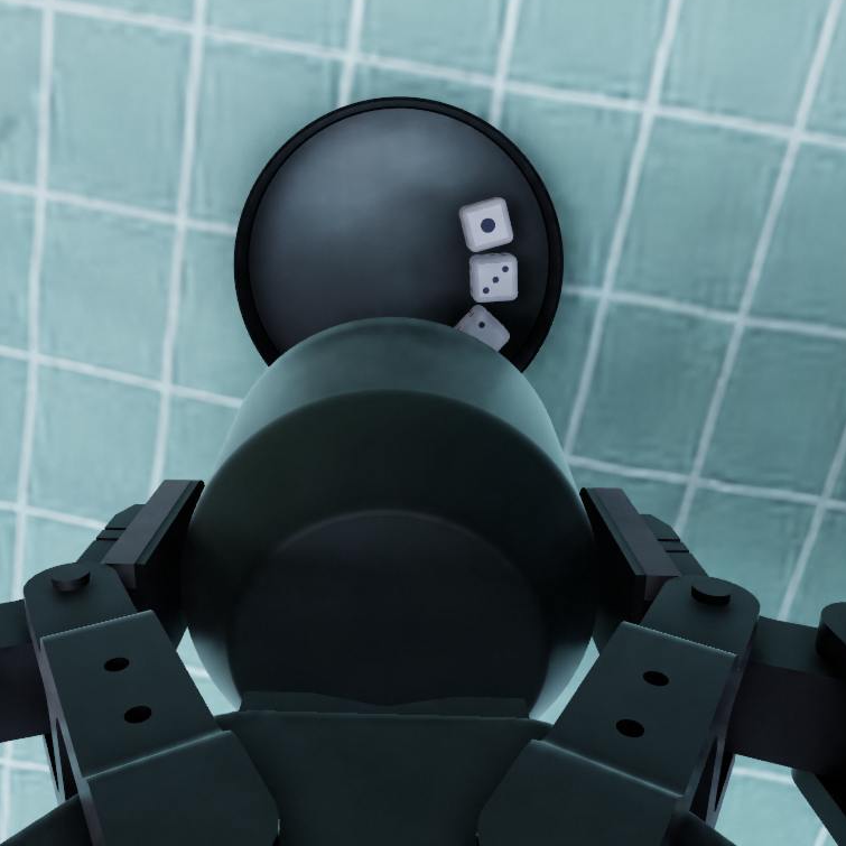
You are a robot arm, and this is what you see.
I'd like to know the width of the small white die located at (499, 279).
12 millimeters.
